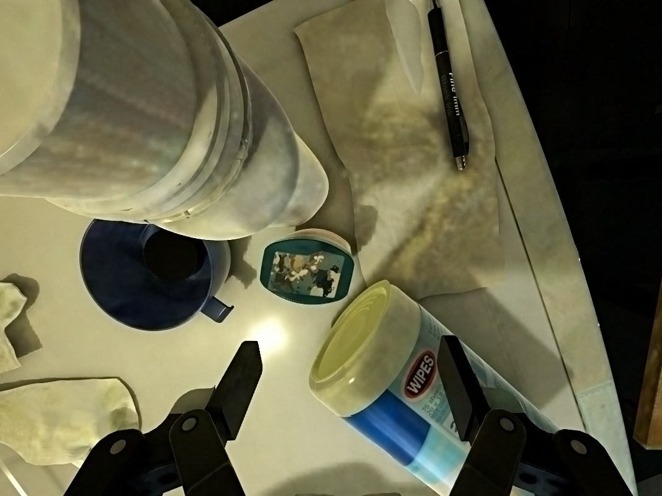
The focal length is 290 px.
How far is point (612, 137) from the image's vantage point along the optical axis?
1.149m

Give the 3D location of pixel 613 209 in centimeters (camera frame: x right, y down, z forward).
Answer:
(127.9, -17.6, 119.6)

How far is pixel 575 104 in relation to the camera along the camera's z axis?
114.0cm

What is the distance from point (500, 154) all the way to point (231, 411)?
0.915ft

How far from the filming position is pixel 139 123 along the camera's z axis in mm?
64

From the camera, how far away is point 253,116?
0.341 feet

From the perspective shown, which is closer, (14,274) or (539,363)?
(539,363)

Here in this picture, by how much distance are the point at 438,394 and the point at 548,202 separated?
8.04 inches

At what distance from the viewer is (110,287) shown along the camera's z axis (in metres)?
0.261

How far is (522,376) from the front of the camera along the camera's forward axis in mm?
284

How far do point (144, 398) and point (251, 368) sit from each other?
0.899ft

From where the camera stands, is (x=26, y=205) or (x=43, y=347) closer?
(x=26, y=205)

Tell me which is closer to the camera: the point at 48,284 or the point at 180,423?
the point at 180,423

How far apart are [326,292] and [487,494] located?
14.5 cm

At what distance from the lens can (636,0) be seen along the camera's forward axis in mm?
1060

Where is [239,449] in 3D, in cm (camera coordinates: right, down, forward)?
(-9.7, 22.1, 32.3)

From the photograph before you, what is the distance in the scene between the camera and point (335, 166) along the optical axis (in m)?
0.266
